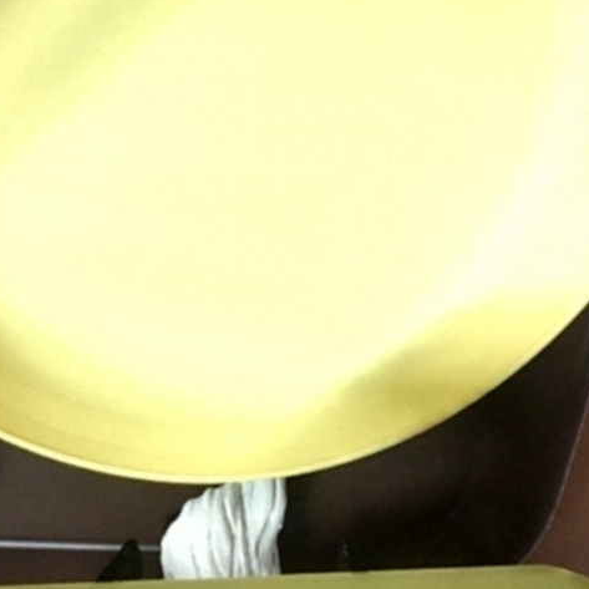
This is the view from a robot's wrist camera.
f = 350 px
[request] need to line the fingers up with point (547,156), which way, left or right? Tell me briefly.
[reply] Point (547,156) lies to the gripper's right.
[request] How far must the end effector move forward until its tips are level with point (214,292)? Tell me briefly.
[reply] In the gripper's forward direction, the gap from the tips to point (214,292) measures 0.014 m.
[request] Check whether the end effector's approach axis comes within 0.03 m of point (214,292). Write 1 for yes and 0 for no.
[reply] 0
